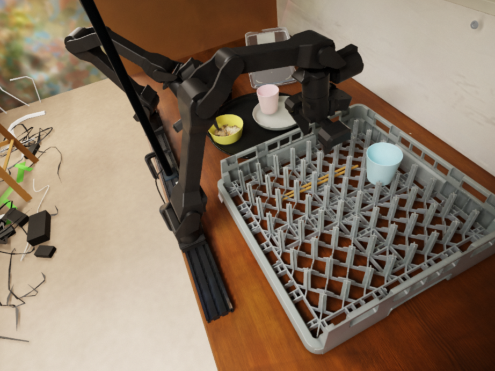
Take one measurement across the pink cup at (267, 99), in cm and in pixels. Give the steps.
True size: about 10.5 cm
Opposite edges: (267, 84), (267, 114)
Size in the image = 114 - 84 = 30 px
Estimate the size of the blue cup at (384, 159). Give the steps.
True size: about 10.3 cm
Opposite edges: (384, 142), (384, 185)
Size in the image = 185 - 142 = 43 px
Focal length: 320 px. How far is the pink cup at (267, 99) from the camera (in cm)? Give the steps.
Depth = focal length * true size / size in the image = 320 * 10.5 / 30 = 112.0 cm
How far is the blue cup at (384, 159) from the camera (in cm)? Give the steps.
Depth = focal length * true size / size in the image = 320 * 10.3 / 43 = 76.7 cm
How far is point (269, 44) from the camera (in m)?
0.59
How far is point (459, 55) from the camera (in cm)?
79.8
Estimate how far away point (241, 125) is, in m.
1.08
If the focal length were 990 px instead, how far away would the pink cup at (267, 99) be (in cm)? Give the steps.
Depth = focal length * true size / size in the image = 990 * 10.5 / 30 = 346.5 cm
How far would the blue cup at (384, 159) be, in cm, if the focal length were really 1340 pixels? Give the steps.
Depth = focal length * true size / size in the image = 1340 * 10.3 / 43 = 321.0 cm
